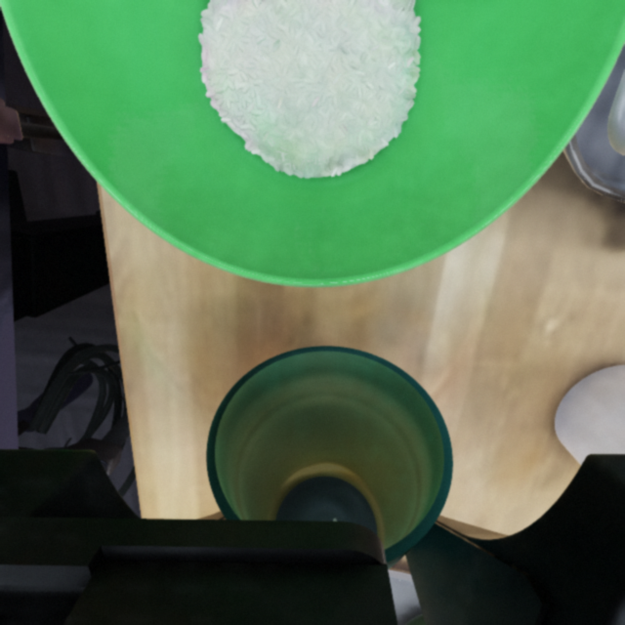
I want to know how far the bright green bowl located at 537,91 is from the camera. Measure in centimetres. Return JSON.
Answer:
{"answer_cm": 10.1}
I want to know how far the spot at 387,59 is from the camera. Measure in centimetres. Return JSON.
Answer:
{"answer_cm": 13.7}
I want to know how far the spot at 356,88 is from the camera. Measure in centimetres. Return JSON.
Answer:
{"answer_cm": 13.9}
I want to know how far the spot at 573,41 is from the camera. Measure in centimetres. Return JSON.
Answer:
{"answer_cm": 9.3}
